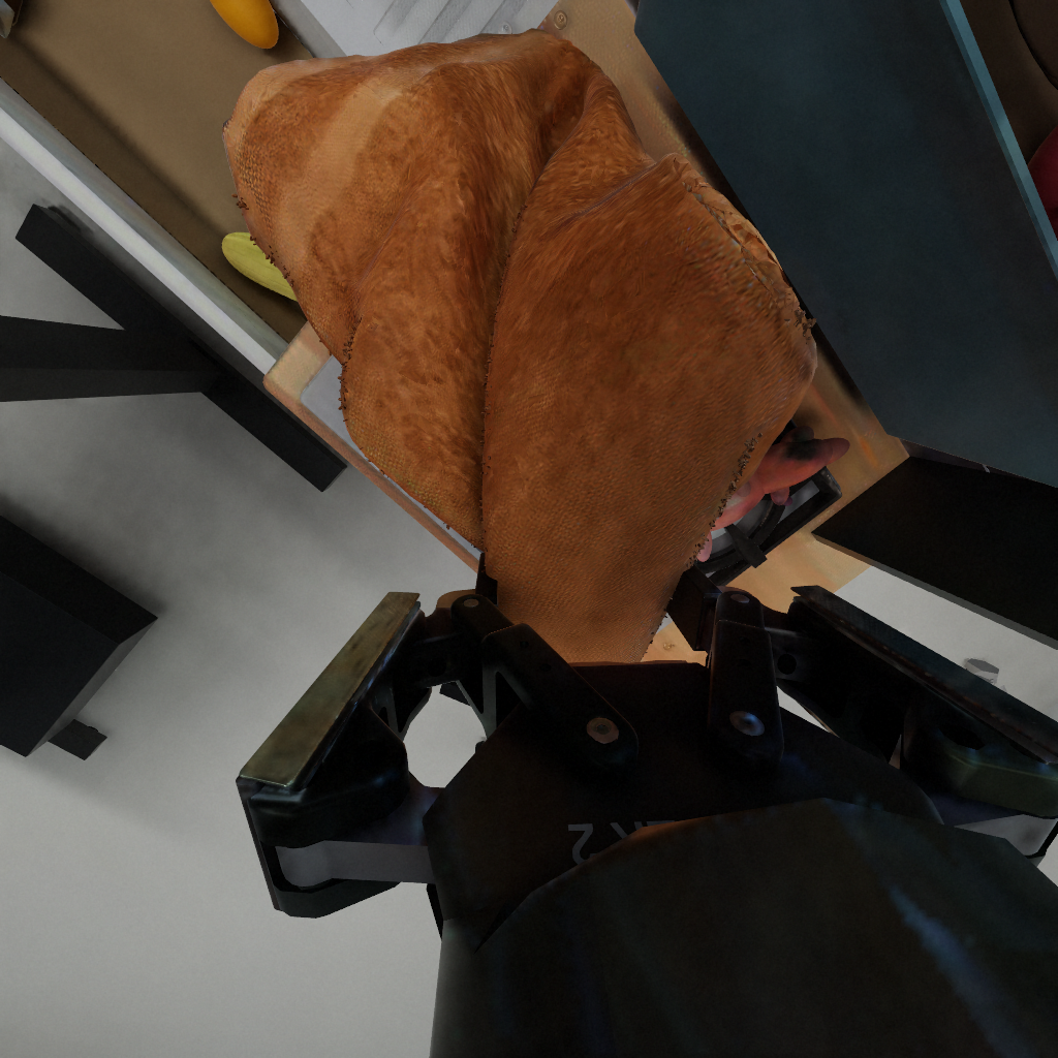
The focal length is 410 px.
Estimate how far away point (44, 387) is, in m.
0.49
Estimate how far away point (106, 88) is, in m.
0.28
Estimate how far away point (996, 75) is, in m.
0.12
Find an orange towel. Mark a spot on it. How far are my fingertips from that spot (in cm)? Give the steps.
Where the fingertips would meet: at (578, 568), depth ≈ 17.2 cm
Orange towel: at (578, 362), depth ≈ 10.2 cm
Forward = object depth − fingertip depth = 10.2 − 17.2 = -7.0 cm
Right of the fingertips ≈ -0.8 cm
Down from the fingertips ≈ -5.7 cm
Total distance = √(forward² + right² + down²) = √((-7.0)² + (-0.8)² + (-5.7)²) = 9.1 cm
